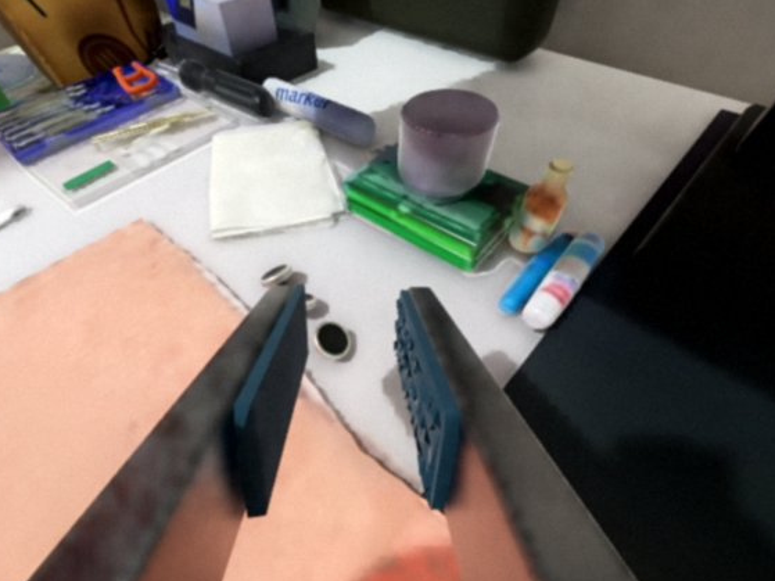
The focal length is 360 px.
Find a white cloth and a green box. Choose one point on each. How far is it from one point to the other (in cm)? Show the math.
White cloth: pixel (277, 165), depth ~ 22.0 cm
Green box: pixel (373, 193), depth ~ 17.9 cm
Offset across the image ~ 6.7 cm
Depth offset = 22.0 - 17.9 = 4.1 cm
Total distance = sqrt(offset across the image**2 + depth offset**2) = sqrt(6.7**2 + 4.1**2) = 7.9 cm
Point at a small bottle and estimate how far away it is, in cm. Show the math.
Pixel: (534, 230)
Edges: (520, 250), (549, 191)
Size in the image = sqrt((549 - 520)**2 + (250 - 191)**2) = 66 px
Real size ~ 3.0 cm
Depth = focal length * real size / size in the image = 360 * 3.0 / 66 = 16.4 cm
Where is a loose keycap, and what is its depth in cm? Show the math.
Pixel: (330, 343)
Edges: (317, 327), (345, 354)
Size in the image = sqrt((345 - 317)**2 + (354 - 327)**2) = 39 px
Real size ~ 1.6 cm
Depth = focal length * real size / size in the image = 360 * 1.6 / 39 = 14.8 cm
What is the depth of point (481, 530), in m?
0.037
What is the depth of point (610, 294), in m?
0.160
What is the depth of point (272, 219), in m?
0.195
